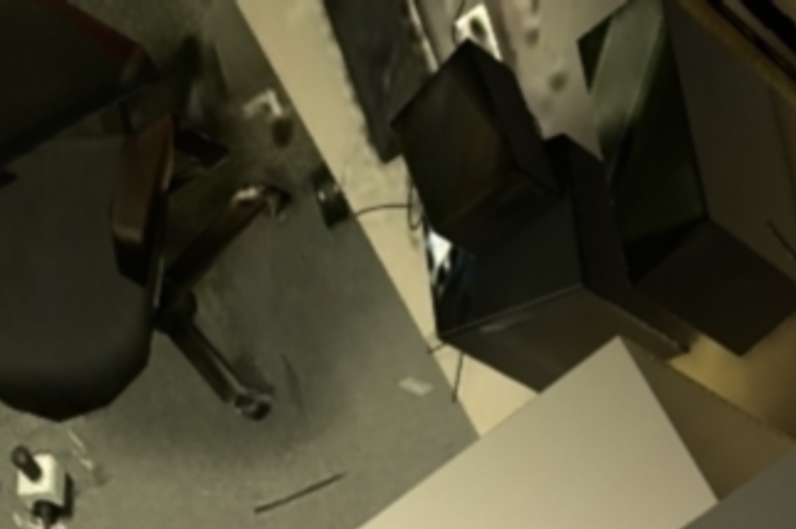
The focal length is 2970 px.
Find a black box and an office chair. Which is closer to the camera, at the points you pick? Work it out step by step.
Black box: pixel (485, 139), depth ≈ 396.3 cm
Office chair: pixel (53, 300), depth ≈ 529.2 cm
Compare the depths: 396.3 < 529.2
Closer to the camera: black box
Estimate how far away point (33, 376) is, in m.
5.285
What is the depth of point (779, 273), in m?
4.155
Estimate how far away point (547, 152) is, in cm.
408.2
